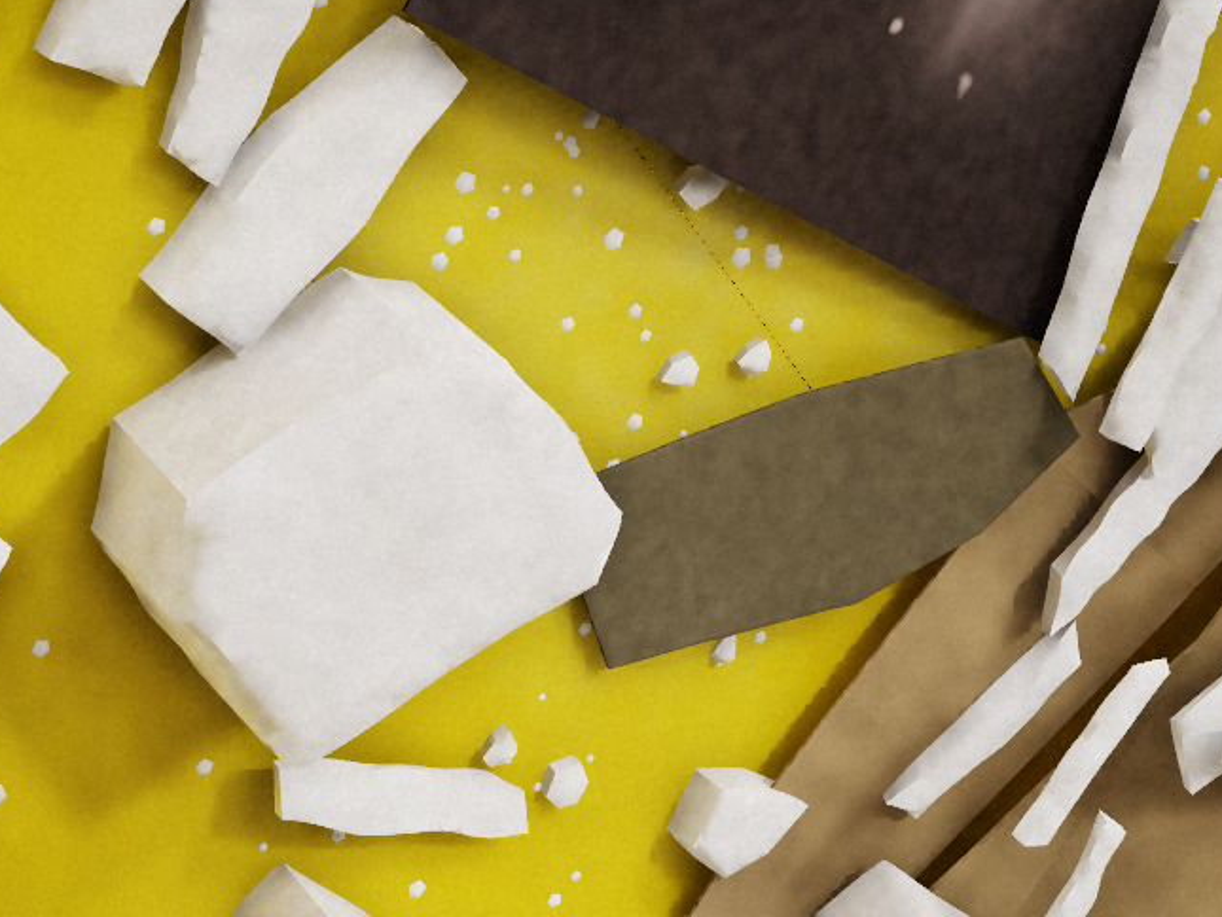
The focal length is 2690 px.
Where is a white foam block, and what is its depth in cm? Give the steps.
Location: (421, 531)
Opposite edges: (161, 625), (526, 386)
Apparent span = sqrt((526 - 161)^2 + (625 - 386)^2) = 436 px
True span: about 3.9 cm
Distance from the camera = focal length * true span / apparent span = 2690 * 3.9 / 436 = 24.1 cm
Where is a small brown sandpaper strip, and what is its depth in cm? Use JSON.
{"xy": [978, 427], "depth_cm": 29.4}
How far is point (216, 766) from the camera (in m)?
0.264
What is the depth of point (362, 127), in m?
0.245
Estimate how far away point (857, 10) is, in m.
0.268
